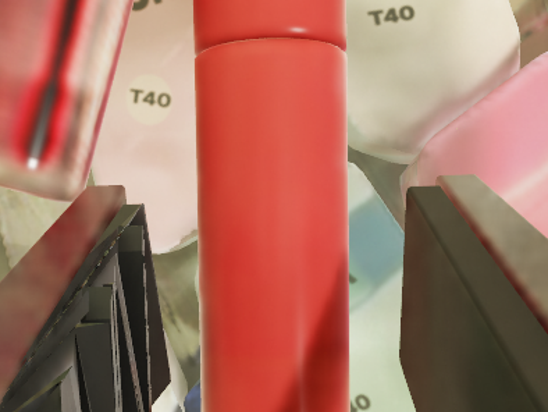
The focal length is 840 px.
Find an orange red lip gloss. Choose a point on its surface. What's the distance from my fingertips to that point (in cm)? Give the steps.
Where the fingertips would meet: at (280, 279), depth ≈ 8.5 cm
Orange red lip gloss: at (302, 254), depth ≈ 8.7 cm
Forward = object depth − fingertip depth = 8.7 − 8.5 = 0.2 cm
Right of the fingertips ≈ 0.2 cm
Down from the fingertips ≈ -0.3 cm
Distance = √(forward² + right² + down²) = √(0.2² + 0.2² + (-0.3)²) = 0.4 cm
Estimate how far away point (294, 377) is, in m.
0.087
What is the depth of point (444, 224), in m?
0.069
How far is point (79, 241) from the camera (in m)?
0.067
